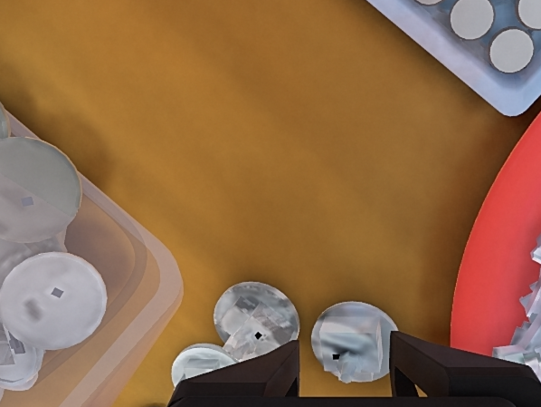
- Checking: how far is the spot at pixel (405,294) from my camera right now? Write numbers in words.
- one hundred eighty-seven millimetres
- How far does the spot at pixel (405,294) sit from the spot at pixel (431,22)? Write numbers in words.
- ninety-one millimetres
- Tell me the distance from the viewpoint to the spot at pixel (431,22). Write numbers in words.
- one hundred thirty-seven millimetres
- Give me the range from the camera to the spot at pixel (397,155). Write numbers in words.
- one hundred seventy-two millimetres
